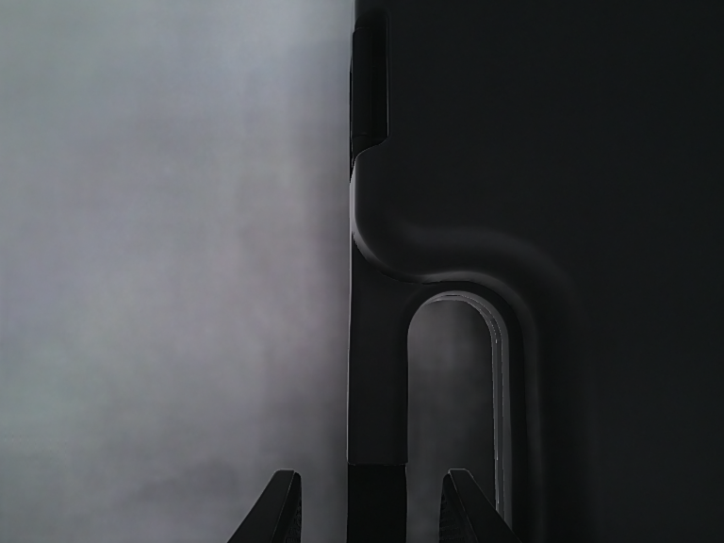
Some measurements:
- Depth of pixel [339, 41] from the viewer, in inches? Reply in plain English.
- That's 7.2 in.
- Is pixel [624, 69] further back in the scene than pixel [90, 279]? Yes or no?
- no
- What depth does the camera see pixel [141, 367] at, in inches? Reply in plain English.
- That's 6.5 in.
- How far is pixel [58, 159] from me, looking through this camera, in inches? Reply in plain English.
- The depth is 7.0 in.
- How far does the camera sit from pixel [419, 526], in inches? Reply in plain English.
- Close to 6.2 in.
